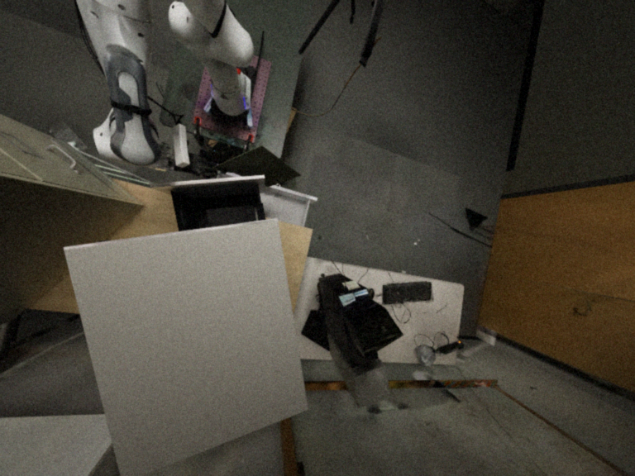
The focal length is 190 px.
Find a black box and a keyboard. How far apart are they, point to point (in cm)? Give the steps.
Black box: pixel (376, 333), depth ≈ 88.7 cm
Keyboard: pixel (389, 297), depth ≈ 152.2 cm
Gap in the image plane ≈ 29.4 cm
Depth gap = 152.2 − 88.7 = 63.5 cm
Distance = √(gap in the image plane² + depth gap²) = √(29.4² + 63.5²) = 70.0 cm
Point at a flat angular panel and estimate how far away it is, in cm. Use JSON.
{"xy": [252, 159], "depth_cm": 74.6}
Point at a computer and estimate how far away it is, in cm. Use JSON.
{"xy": [335, 286], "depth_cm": 113.1}
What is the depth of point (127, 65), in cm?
39.0
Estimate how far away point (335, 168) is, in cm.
211.1
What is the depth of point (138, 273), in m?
0.374
